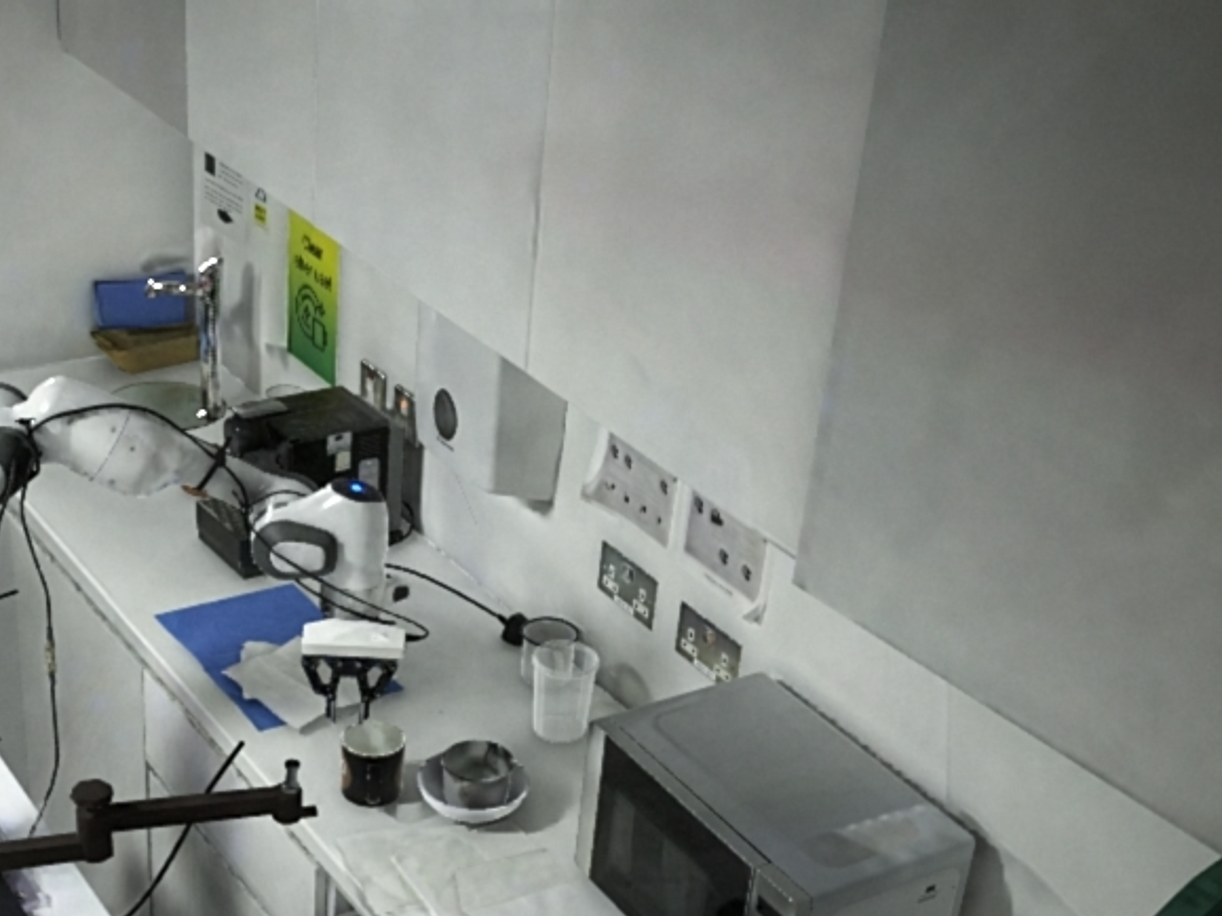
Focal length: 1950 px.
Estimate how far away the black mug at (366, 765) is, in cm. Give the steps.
Physical size ≈ 8.8 cm
Endpoints: (340, 765), (403, 765)
Apparent size = 403 − 340 = 63 px
Distance from the camera = focal length × physical size ÷ apparent size = 1950 × 8.8 ÷ 63 = 272.4 cm
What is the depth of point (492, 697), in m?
3.045
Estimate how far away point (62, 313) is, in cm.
392.5
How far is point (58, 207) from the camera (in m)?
3.814
